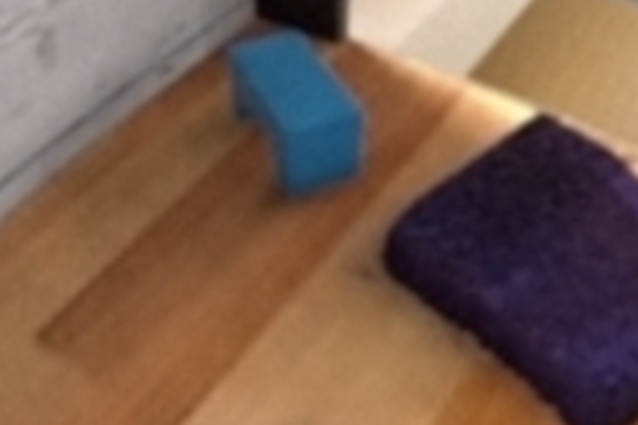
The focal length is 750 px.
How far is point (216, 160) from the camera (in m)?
0.29
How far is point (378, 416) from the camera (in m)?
0.21
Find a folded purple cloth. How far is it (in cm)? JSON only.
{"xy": [578, 250], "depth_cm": 23.9}
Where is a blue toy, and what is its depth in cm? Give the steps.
Location: (303, 144)
Edges: (265, 130), (341, 82)
Size in pixels = sqrt((341 - 265)**2 + (130 - 82)**2) = 90 px
True size ~ 3.3 cm
Depth = focal length * true size / size in pixels = 750 * 3.3 / 90 = 27.5 cm
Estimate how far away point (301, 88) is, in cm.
26.5
